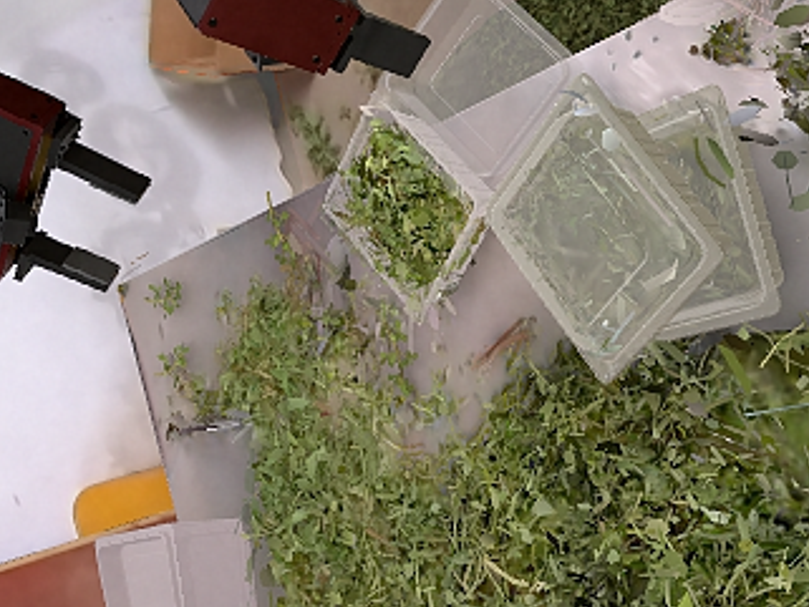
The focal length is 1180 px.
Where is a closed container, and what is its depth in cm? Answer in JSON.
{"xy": [613, 200], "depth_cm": 60.3}
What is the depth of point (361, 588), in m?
0.92
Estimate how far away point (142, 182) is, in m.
0.87
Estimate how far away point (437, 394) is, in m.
0.89
